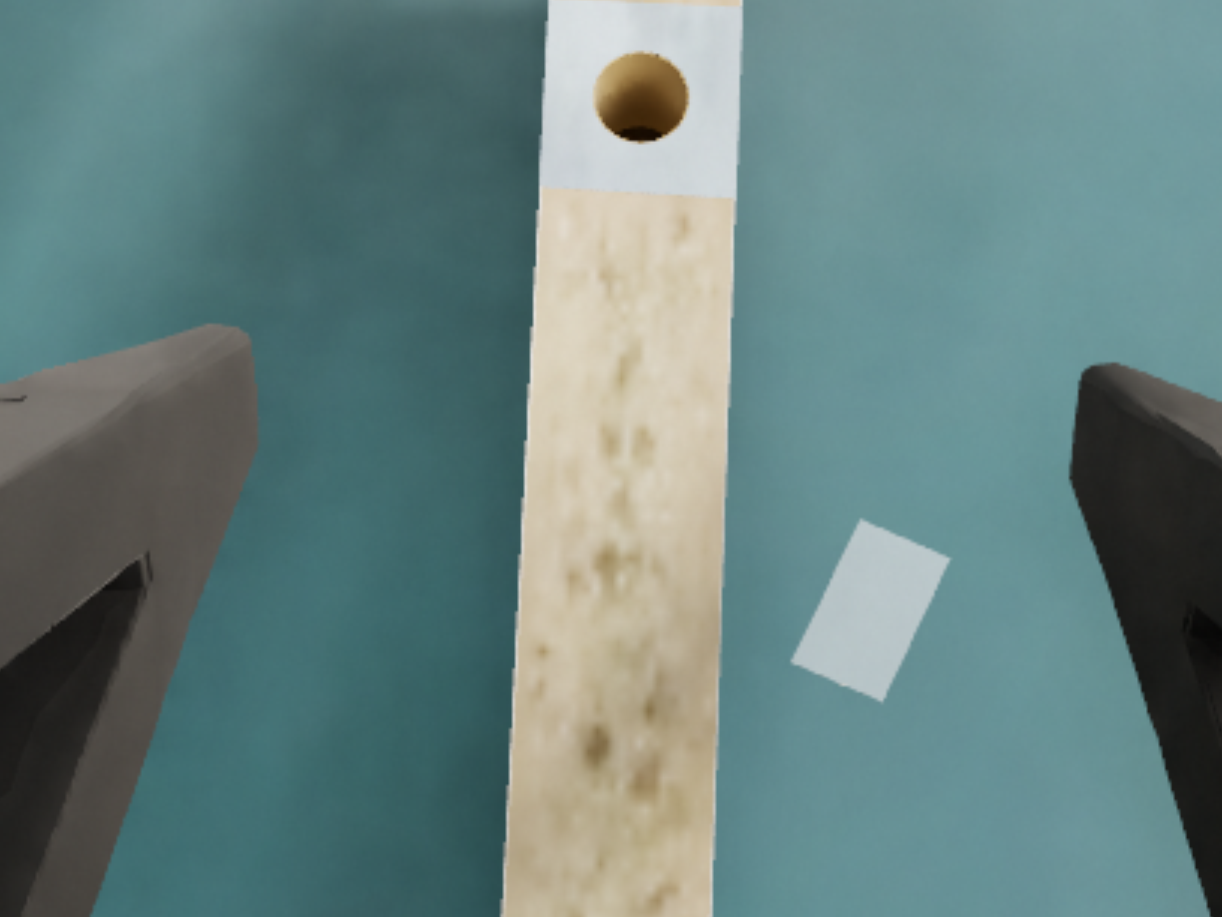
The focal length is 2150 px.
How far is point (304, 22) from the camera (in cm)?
23.8
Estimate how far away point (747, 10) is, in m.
0.240
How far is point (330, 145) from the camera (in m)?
0.235
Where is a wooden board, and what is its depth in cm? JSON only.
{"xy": [633, 265], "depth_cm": 17.7}
